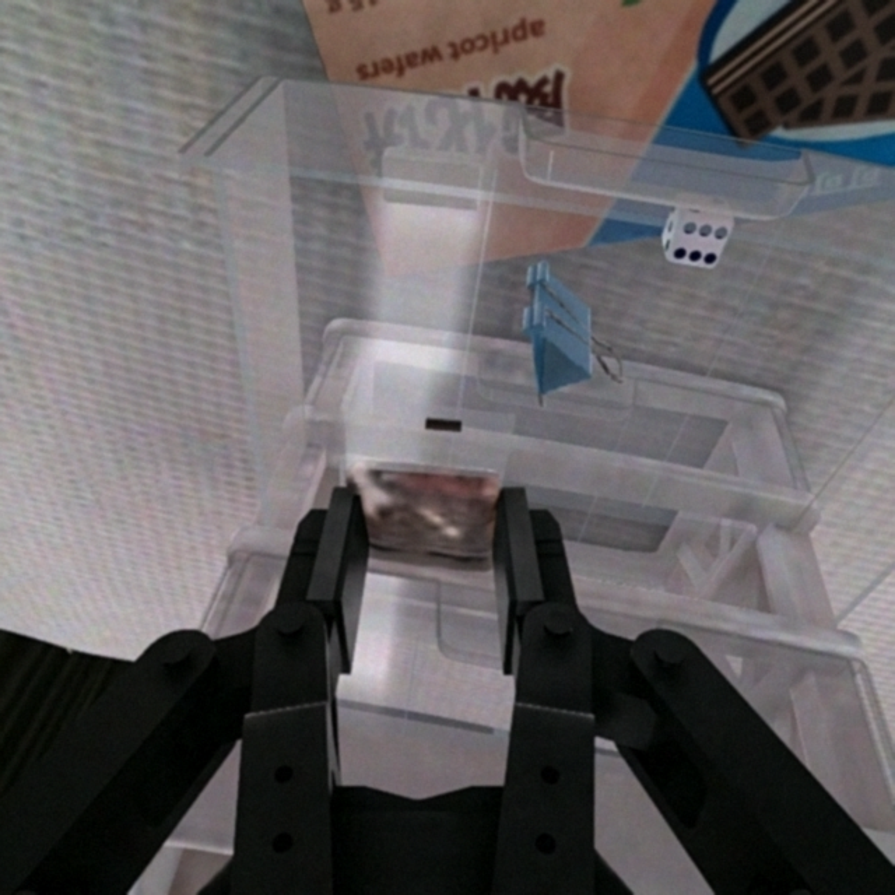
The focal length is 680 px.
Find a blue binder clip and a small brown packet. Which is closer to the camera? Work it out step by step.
Blue binder clip: pixel (565, 346), depth ≈ 18.4 cm
Small brown packet: pixel (407, 498), depth ≈ 15.0 cm
Compare the depths: 15.0 < 18.4
Closer to the camera: small brown packet
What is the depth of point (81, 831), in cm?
9.3
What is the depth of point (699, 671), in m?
0.111
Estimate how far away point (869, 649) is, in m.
0.440
